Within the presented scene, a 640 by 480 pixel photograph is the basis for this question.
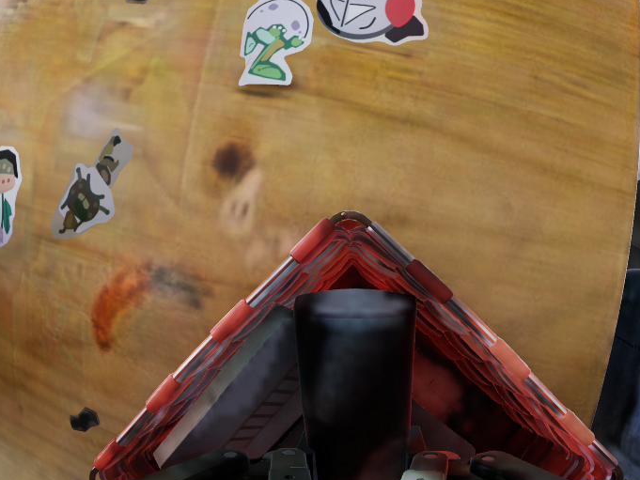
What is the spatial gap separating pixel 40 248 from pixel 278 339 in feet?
0.561

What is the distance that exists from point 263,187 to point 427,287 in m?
0.116

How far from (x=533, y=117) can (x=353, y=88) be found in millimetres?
91

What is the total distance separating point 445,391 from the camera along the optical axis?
19.1cm

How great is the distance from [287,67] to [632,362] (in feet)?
0.808

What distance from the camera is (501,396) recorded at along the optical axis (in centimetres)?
17.3

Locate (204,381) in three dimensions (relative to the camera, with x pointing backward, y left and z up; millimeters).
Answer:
(-151, 41, -49)

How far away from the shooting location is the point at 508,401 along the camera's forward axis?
169 mm

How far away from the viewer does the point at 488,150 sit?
20.4 centimetres

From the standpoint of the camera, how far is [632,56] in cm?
19.9

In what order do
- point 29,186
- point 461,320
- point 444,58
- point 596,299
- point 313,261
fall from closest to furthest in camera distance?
point 461,320 < point 313,261 < point 596,299 < point 444,58 < point 29,186

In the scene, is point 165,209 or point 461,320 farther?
point 165,209

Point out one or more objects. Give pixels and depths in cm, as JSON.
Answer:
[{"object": "dark elongated box", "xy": [367, 462], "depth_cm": 14.9}]

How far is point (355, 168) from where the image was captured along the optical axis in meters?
0.210

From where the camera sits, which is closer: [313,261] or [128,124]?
[313,261]

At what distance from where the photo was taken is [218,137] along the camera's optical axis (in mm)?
220

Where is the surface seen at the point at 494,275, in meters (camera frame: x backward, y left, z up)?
(-0.198, -0.080, -0.017)

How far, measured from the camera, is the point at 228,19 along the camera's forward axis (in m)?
0.227
